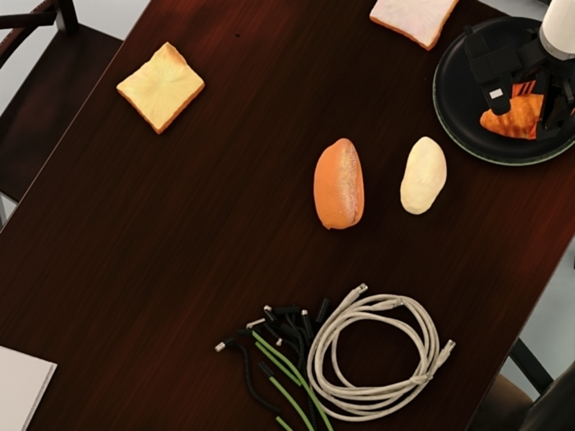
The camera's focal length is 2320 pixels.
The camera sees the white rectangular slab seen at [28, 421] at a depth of 11.7 feet.
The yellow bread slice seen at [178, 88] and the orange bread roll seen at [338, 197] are 1.1 feet apart.
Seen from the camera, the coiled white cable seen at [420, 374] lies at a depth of 11.6 feet.
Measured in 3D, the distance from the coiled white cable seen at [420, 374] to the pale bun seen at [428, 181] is 1.0 feet.
